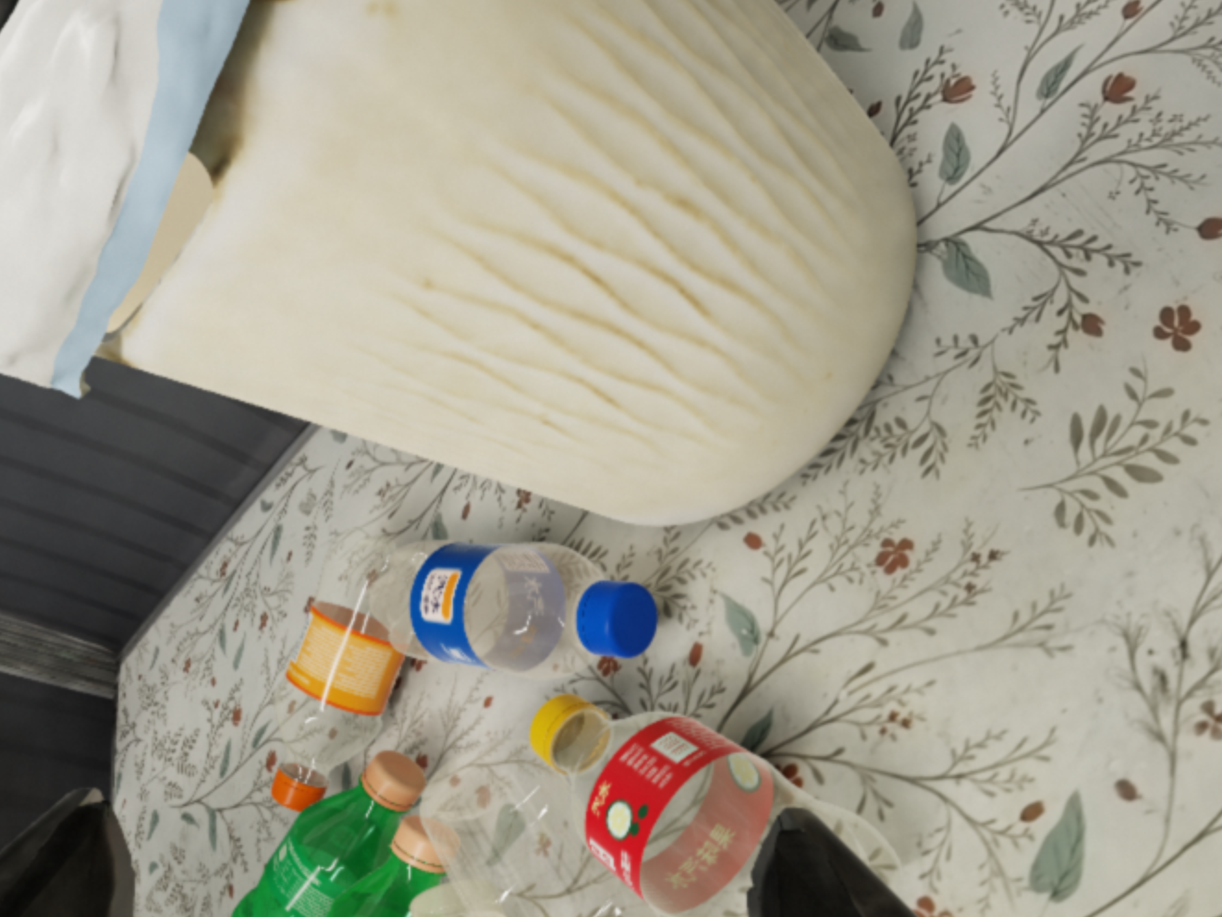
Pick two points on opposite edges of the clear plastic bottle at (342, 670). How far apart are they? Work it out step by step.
Real size ≈ 14.4 cm
Endpoints: (301, 781), (391, 539)
Apparent size = sqrt((391 - 301)^2 + (781 - 539)^2) = 258 px
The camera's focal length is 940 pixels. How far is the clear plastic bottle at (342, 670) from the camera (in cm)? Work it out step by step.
Distance = focal length * real size / apparent size = 940 * 14.4 / 258 = 52.5 cm
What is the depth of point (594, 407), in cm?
29.1
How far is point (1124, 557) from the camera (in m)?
0.238
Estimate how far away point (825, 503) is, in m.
0.336
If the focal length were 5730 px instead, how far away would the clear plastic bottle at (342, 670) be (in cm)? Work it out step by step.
Distance = focal length * real size / apparent size = 5730 * 14.4 / 258 = 319.8 cm
